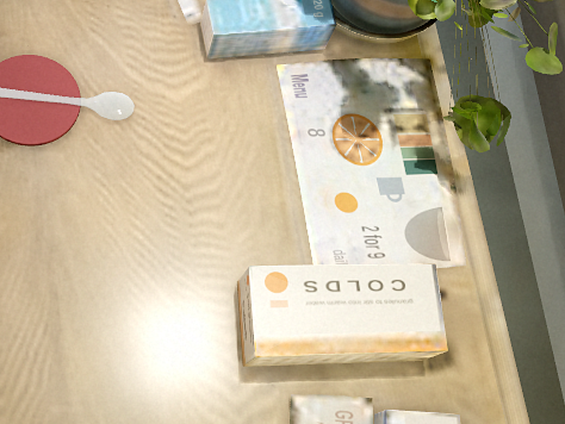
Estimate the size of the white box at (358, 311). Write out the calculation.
Real size ≈ 16.7 cm
Opposite edges: (239, 316), (442, 309)
Size in the image = √((442 − 239)² + (316 − 309)²) = 203 px
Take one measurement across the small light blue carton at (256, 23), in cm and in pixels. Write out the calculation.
Real size ≈ 12.2 cm
Opposite edges: (201, 28), (334, 17)
Size in the image = √((334 − 201)² + (28 − 17)²) = 133 px
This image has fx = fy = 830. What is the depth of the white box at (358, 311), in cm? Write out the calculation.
Distance from the camera = focal length × real size / size in the image = 830 × 16.7 / 203 = 68.3 cm
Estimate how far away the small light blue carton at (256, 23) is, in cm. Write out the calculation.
Distance from the camera = focal length × real size / size in the image = 830 × 12.2 / 133 = 76.1 cm
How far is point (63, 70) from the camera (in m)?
0.742
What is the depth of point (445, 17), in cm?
62.0
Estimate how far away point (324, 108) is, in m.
0.773
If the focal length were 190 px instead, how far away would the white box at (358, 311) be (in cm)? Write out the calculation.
Distance from the camera = focal length × real size / size in the image = 190 × 16.7 / 203 = 15.6 cm
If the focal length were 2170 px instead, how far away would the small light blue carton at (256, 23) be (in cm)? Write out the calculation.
Distance from the camera = focal length × real size / size in the image = 2170 × 12.2 / 133 = 199.1 cm
